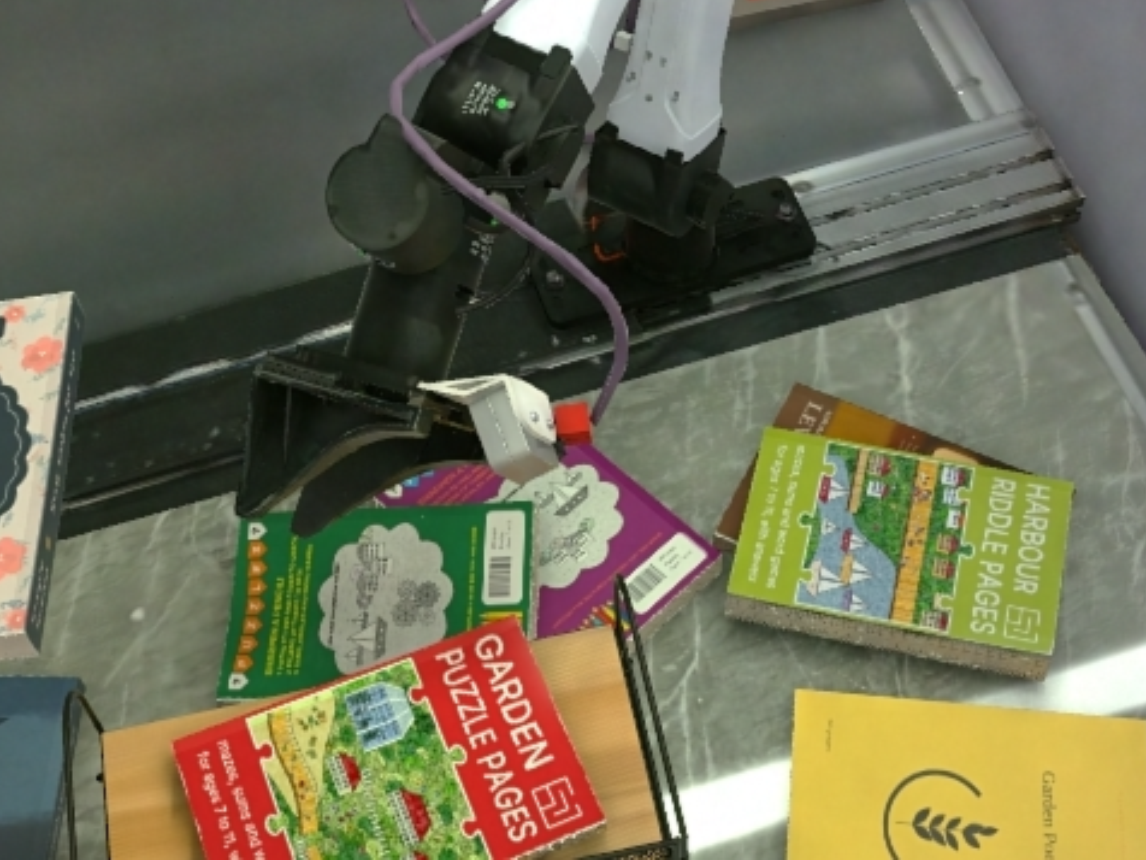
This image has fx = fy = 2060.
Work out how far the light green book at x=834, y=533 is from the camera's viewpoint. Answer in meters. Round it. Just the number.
1.3
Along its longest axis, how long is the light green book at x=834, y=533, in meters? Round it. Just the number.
0.2
